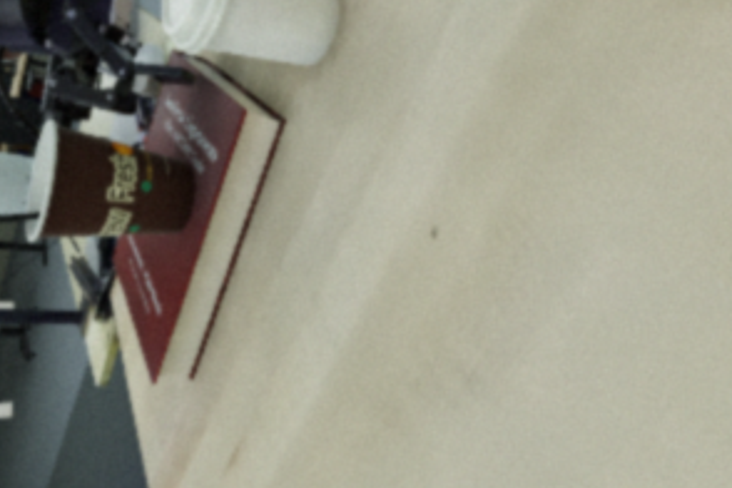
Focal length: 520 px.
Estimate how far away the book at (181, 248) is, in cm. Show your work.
True size ≈ 25.9 cm
Endpoints: (147, 370), (230, 77)
Apparent size = sqrt((230 - 147)^2 + (370 - 77)^2) = 305 px
Distance = focal length * true size / apparent size = 520 * 25.9 / 305 = 44.2 cm
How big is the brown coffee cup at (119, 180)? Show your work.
True size ≈ 12.9 cm
Endpoints: (29, 180), (193, 180)
Apparent size = 193 - 29 = 164 px
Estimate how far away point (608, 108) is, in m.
0.19
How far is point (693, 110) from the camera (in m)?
0.17
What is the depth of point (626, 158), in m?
0.19
